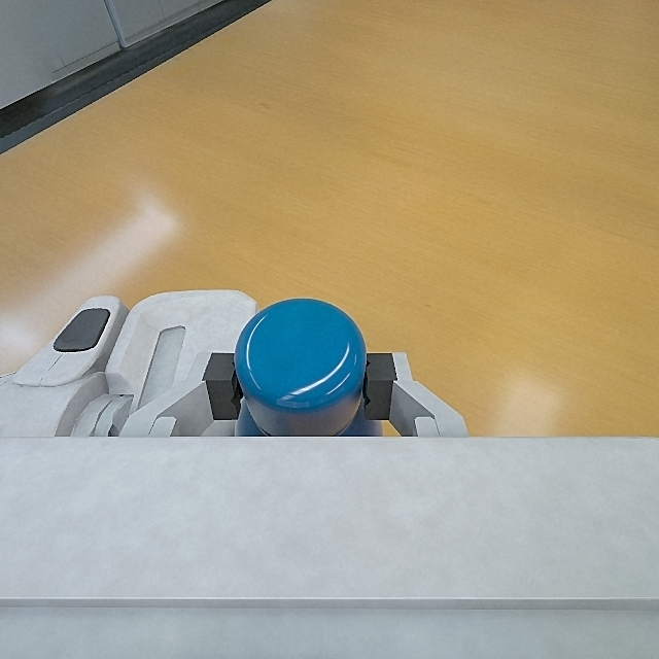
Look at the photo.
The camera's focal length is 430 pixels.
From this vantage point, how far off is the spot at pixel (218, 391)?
5.4 in
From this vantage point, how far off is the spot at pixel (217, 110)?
27.4 in
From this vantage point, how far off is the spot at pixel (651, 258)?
19.4 in
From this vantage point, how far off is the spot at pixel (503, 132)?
25.4 in
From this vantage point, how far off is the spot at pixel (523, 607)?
2.9 in
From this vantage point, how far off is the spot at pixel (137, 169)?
23.9 in
